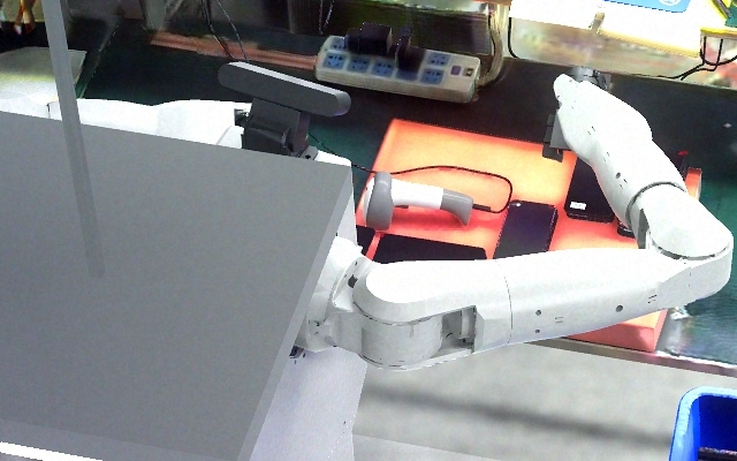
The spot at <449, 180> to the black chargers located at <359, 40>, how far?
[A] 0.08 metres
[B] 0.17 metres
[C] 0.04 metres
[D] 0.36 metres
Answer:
D
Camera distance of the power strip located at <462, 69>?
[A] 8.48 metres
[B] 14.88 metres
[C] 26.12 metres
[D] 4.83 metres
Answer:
D
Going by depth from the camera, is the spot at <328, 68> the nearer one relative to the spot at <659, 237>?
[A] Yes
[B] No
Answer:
B
